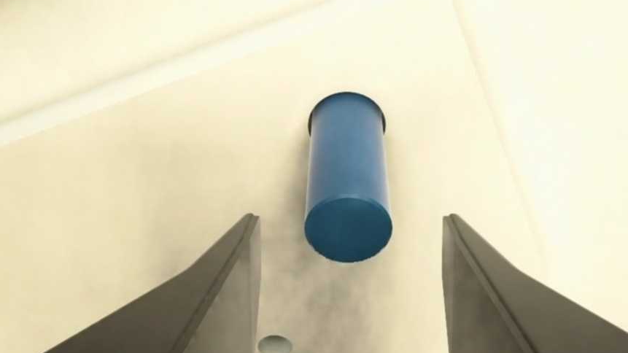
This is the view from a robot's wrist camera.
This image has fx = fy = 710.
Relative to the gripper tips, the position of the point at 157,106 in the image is higher.
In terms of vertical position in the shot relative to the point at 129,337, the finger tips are further up.
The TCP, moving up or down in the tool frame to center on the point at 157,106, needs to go 0.8 inches up.
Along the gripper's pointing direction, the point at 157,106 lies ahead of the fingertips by 1.2 inches.
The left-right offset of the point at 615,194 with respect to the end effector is 2.7 inches to the right.
